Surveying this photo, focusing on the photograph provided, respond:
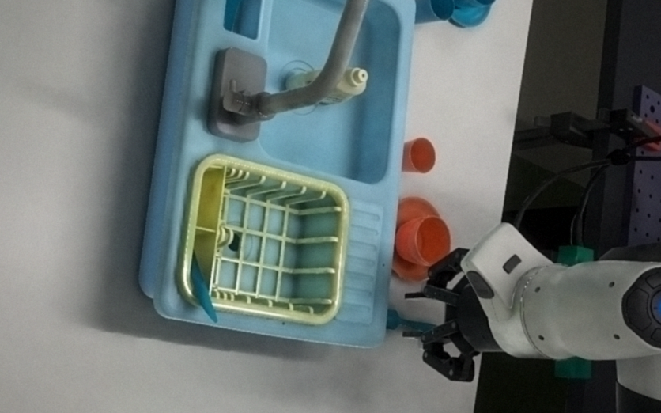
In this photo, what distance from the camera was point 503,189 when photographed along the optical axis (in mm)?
1359

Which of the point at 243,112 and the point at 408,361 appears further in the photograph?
the point at 408,361

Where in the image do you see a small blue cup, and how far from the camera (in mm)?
(440, 5), 1259 mm

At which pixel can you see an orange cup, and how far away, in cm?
[422,243], 124.9 cm

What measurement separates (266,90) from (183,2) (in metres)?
0.122

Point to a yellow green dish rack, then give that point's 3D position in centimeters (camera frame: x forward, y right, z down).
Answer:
(202, 215), at (97.6, -11.9, 0.8)

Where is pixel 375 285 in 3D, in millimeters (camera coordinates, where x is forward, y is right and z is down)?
(1075, 46, 81)

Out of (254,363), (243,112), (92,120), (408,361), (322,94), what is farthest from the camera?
(408,361)

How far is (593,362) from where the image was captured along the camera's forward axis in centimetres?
127.0

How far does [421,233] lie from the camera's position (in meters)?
1.248

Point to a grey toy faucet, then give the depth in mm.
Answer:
(239,123), 960 mm

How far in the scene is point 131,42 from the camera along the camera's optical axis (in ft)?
3.374

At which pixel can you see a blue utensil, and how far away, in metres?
[206, 307], 0.919 metres

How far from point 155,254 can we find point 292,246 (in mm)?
161

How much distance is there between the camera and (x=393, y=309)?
1.211 meters

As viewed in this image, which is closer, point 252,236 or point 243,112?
point 243,112

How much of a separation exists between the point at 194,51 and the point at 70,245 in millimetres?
214

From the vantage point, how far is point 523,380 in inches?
80.63

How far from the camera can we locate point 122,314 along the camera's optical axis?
39.46 inches

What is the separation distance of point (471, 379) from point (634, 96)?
1.625ft

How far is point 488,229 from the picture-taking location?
1336 millimetres

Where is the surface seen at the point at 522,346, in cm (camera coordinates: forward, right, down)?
(96.7, 17.6, 12.8)
